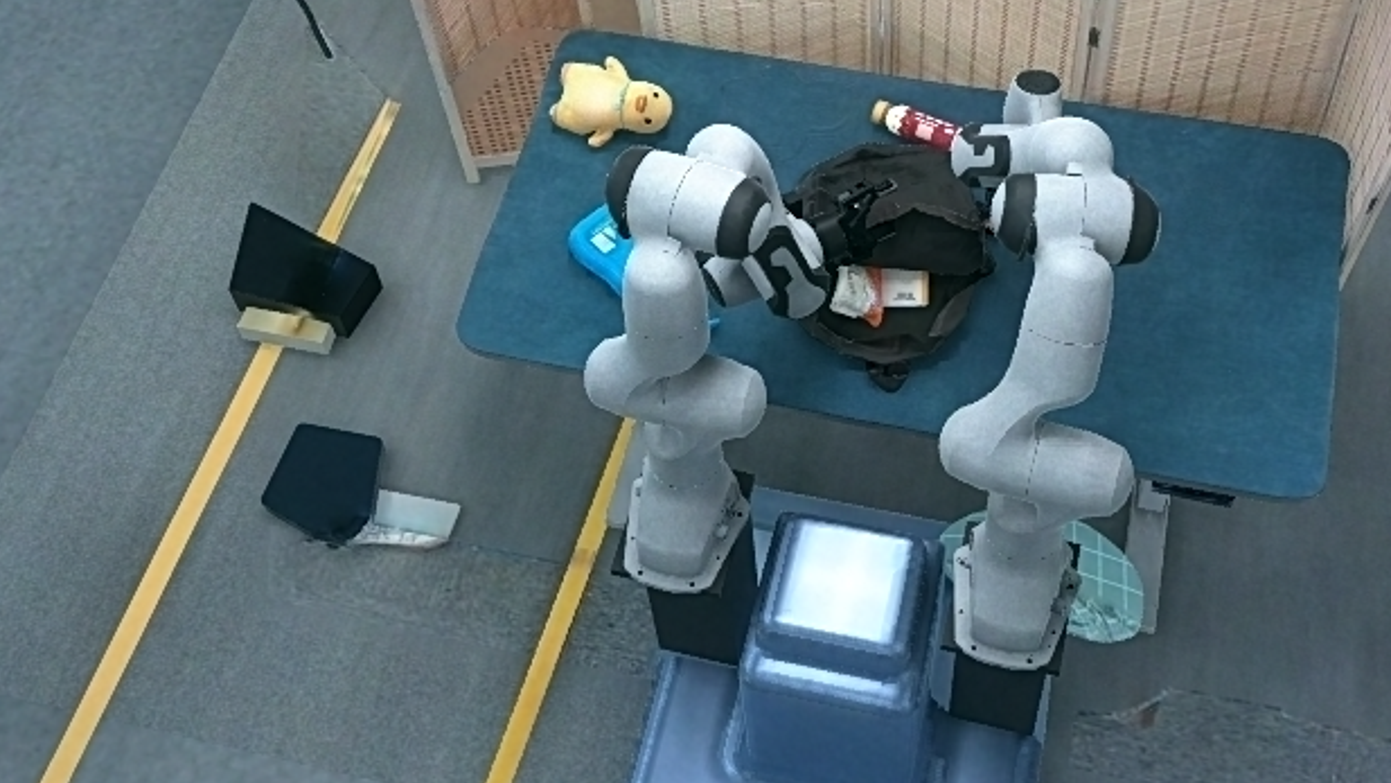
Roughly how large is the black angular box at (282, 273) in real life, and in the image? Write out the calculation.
Real span ≈ 31.5 cm
Endpoints: (237, 251), (365, 315)
Span in pixels = √((365 - 237)² + (315 - 251)²) = 143 px
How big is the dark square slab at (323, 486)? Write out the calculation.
Real span ≈ 23.6 cm
Endpoints: (310, 536), (339, 429)
Span in pixels = √((339 - 310)² + (536 - 429)²) = 111 px
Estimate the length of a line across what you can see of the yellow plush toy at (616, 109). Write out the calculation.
Real span ≈ 19.4 cm
Endpoints: (561, 77), (654, 132)
Span in pixels = √((654 - 561)² + (132 - 77)²) = 108 px
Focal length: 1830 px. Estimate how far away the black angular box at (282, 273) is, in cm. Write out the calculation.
Distance from the camera = focal length · real span / span in pixels = 1830 · 31.5 / 143 = 403.1 cm
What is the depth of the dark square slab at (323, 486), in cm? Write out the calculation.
Distance from the camera = focal length · real span / span in pixels = 1830 · 23.6 / 111 = 389.1 cm
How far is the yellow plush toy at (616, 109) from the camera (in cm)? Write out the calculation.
Distance from the camera = focal length · real span / span in pixels = 1830 · 19.4 / 108 = 328.7 cm
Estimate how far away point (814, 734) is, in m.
2.783
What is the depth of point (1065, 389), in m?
2.343
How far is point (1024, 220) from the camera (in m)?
2.361
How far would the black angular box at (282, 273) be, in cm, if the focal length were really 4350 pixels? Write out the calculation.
Distance from the camera = focal length · real span / span in pixels = 4350 · 31.5 / 143 = 958.2 cm
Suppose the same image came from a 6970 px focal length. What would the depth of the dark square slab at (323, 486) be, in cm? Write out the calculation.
Distance from the camera = focal length · real span / span in pixels = 6970 · 23.6 / 111 = 1481.9 cm
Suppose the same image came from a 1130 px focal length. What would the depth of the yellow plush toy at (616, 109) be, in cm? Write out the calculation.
Distance from the camera = focal length · real span / span in pixels = 1130 · 19.4 / 108 = 203.0 cm
